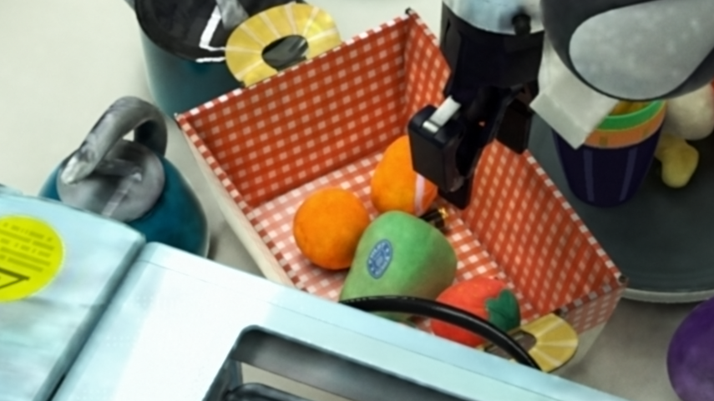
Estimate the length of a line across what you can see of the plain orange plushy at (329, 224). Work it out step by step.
Physical size ≈ 5.3 cm
Edge pixels: (312, 261), (346, 190)
Apparent size = √((346 − 312)² + (261 − 190)²) = 79 px
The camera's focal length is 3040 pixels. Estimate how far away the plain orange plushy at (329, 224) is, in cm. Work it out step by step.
Depth = focal length × physical size ÷ apparent size = 3040 × 5.3 ÷ 79 = 203.9 cm
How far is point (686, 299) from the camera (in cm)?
197.0
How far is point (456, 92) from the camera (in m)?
1.774
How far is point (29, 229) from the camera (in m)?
1.775
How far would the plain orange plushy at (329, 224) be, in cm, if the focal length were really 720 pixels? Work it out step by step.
Depth = focal length × physical size ÷ apparent size = 720 × 5.3 ÷ 79 = 48.3 cm
